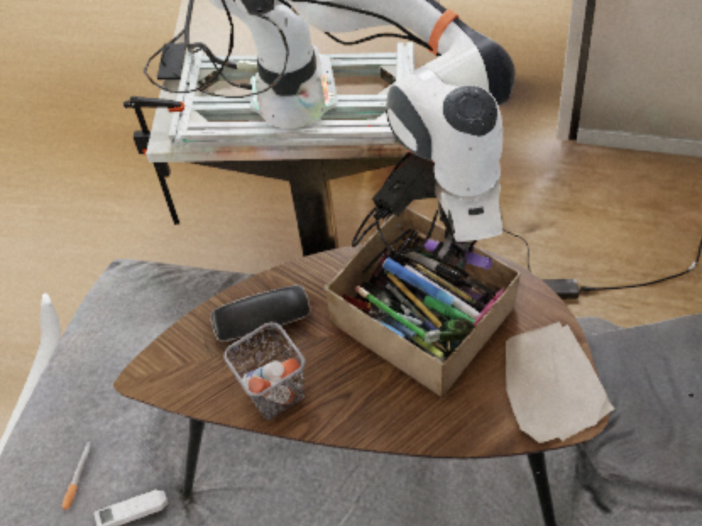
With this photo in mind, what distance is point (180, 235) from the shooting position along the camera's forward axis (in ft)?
9.908

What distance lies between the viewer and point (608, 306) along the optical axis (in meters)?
2.762

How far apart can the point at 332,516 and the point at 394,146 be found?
75.3cm

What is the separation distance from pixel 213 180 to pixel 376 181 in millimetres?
494

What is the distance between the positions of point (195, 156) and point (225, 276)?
33.5 cm

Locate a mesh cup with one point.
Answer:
[266,411]

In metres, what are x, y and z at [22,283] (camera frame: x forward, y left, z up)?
(2.954, 0.932, -0.057)

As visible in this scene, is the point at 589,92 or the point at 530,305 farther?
the point at 589,92

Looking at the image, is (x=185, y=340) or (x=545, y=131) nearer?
(x=185, y=340)

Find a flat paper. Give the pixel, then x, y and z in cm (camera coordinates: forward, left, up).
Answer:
[562, 403], at (157.1, -32.1, -21.3)

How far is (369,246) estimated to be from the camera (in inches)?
65.15

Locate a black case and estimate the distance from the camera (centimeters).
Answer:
(291, 298), 167.8 centimeters

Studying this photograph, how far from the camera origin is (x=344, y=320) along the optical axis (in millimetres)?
1639

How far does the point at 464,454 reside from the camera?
1.540 m

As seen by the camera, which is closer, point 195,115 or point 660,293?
point 195,115

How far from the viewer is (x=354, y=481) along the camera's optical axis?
2.016 meters

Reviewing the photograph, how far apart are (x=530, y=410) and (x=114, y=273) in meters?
1.198

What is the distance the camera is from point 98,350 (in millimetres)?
2259

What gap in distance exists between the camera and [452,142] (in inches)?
50.71

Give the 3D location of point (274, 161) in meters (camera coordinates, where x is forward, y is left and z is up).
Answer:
(2.227, 0.164, 0.218)
